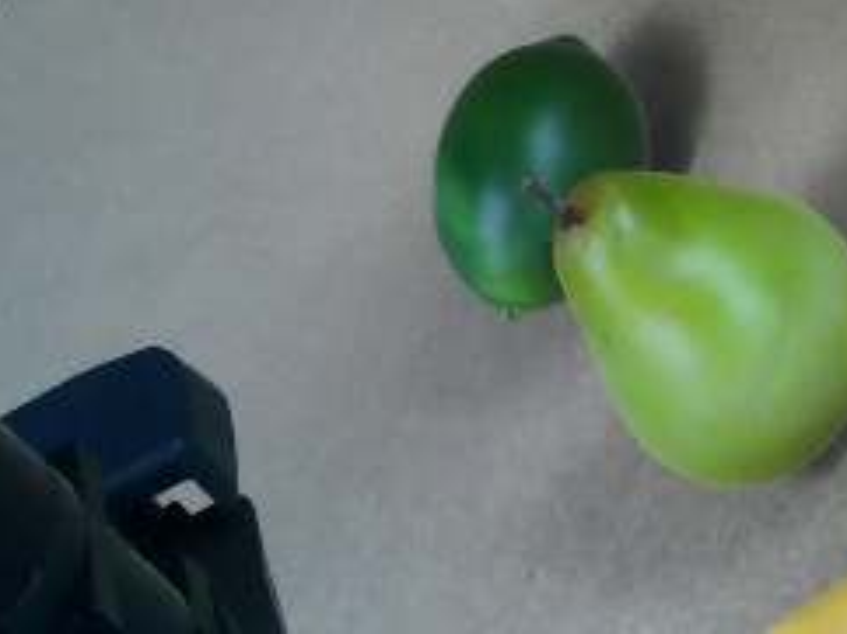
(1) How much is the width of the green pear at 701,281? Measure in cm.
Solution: 7
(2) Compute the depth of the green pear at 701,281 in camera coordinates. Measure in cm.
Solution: 131
